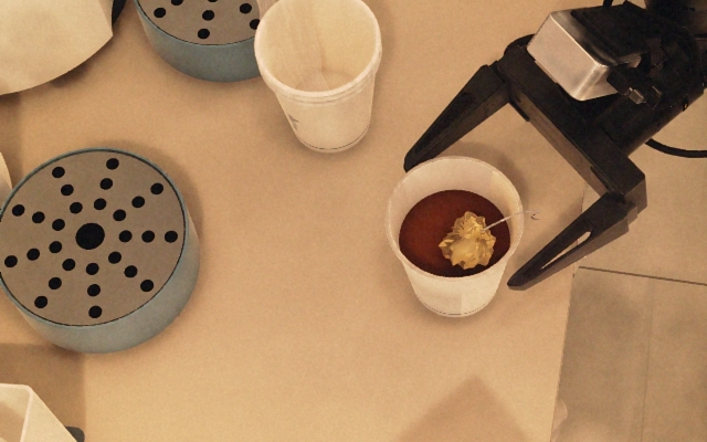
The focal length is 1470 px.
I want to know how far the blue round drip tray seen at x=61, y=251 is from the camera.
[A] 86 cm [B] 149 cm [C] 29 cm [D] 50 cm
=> A
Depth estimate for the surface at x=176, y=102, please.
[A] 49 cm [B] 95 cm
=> B
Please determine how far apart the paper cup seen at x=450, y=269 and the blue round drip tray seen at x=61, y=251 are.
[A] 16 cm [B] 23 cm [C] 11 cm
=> B
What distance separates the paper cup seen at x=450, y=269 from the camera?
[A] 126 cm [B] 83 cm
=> B
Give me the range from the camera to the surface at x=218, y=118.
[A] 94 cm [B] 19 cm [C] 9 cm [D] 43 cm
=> A
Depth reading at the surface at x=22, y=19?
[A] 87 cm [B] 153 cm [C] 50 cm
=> A
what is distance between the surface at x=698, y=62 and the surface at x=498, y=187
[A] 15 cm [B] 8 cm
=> A
